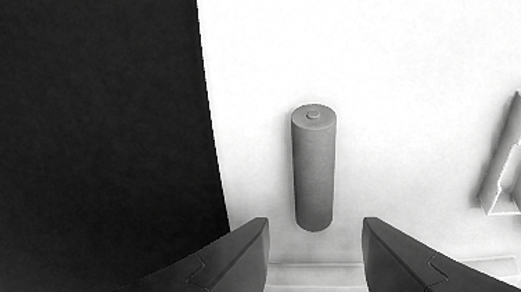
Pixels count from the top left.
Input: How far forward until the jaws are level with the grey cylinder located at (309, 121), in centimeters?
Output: Around 1.8 centimeters forward.
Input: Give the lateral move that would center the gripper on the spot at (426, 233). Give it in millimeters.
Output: 53 millimeters right to line up with the spot at (426, 233).
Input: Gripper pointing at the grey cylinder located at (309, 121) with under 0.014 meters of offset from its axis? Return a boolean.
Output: false
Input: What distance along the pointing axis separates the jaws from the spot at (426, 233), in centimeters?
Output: 4.5 centimeters or so.
